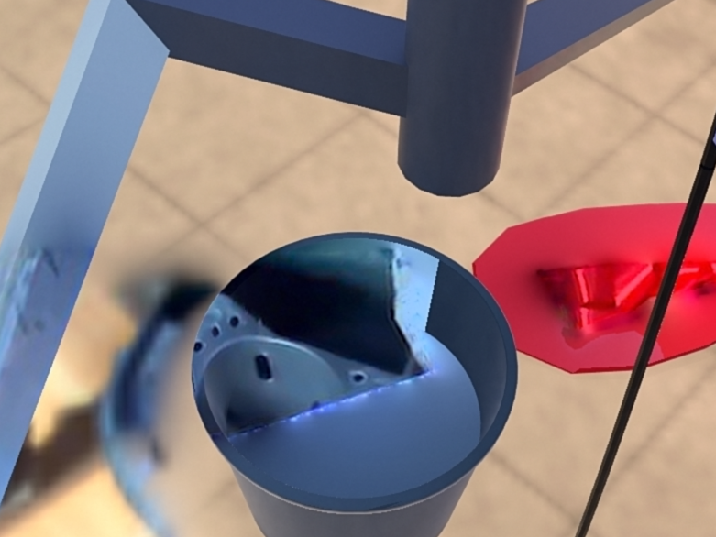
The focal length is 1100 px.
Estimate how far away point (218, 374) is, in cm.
105.7
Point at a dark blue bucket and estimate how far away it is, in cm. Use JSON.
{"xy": [354, 384], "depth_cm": 112.1}
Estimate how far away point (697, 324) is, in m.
1.305
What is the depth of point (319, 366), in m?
1.132
